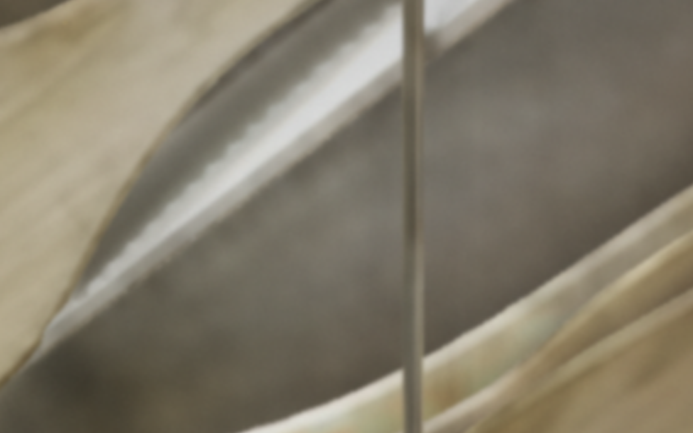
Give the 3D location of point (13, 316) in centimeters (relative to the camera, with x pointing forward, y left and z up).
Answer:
(26.3, 5.3, -1.6)

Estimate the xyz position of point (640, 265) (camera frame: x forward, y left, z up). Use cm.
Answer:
(24.3, -4.3, -0.7)

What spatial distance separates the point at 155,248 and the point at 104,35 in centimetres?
3.2

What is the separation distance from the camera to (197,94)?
0.247 m

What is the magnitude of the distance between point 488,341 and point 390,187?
1.69 inches

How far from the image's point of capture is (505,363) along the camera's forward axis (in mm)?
254

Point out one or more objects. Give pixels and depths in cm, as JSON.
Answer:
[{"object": "wooden utensil", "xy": [35, 192], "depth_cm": 25.6}]

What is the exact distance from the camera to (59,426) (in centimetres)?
31.8

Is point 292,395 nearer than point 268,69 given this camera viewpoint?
No

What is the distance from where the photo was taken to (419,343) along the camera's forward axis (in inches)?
9.24

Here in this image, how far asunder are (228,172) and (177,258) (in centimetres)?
6.0

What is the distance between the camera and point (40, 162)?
0.254 m

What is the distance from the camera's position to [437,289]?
0.293 meters

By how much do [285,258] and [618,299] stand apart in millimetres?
75

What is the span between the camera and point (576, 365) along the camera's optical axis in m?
0.243

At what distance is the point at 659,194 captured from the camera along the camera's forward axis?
27.4 centimetres
